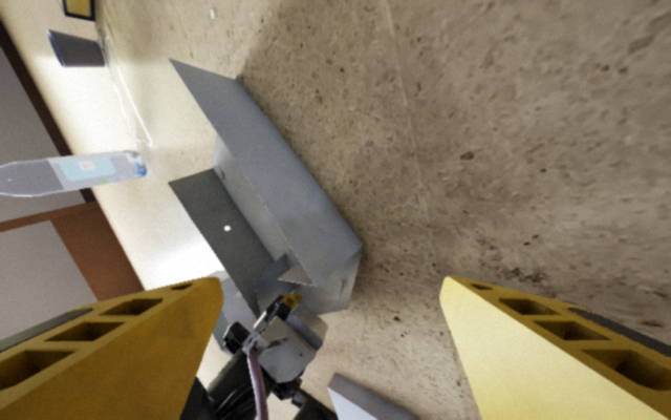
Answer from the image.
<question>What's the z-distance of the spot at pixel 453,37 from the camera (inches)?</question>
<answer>5.8 inches, roughly.</answer>
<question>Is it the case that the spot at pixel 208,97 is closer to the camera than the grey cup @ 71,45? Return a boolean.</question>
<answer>true</answer>
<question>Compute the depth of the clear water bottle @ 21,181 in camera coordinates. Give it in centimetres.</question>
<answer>Approximately 53.0 centimetres.</answer>
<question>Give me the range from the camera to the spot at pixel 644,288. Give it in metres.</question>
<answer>Estimated at 0.134 metres.</answer>
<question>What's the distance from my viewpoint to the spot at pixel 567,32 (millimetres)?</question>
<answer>About 119 millimetres.</answer>
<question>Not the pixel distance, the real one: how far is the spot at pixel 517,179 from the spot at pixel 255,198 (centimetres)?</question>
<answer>approx 33.3 centimetres</answer>
